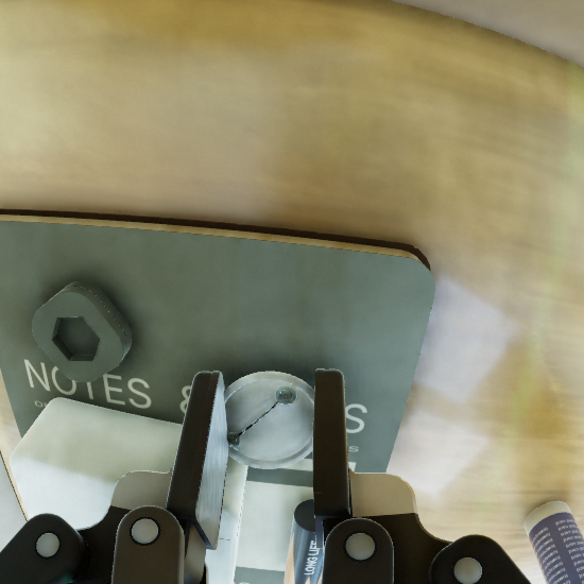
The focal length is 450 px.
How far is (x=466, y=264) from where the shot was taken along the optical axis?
114mm

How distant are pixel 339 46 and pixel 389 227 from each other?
0.05 m

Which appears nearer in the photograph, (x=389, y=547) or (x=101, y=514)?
(x=389, y=547)

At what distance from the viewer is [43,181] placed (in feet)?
0.36

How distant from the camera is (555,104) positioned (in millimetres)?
95

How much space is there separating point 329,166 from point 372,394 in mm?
62

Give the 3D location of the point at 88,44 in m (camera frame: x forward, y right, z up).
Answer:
(0.095, -0.053, 0.063)

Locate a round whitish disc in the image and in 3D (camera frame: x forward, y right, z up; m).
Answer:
(280, 424), at (0.110, -0.003, -0.033)

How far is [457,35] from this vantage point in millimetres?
91

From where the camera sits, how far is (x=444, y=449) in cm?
14.0

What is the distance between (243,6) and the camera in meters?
0.09

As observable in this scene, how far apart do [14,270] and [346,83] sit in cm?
10.2

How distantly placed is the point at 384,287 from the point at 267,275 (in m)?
0.03

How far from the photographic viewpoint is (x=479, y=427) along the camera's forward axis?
13.6 centimetres

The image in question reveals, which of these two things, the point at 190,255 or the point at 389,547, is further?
the point at 190,255

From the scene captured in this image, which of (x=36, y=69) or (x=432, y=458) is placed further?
(x=432, y=458)

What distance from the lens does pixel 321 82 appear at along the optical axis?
0.321 feet

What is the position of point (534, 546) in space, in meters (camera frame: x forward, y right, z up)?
(0.143, 0.098, -0.103)

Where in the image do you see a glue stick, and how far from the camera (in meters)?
(549, 532), 0.139 meters
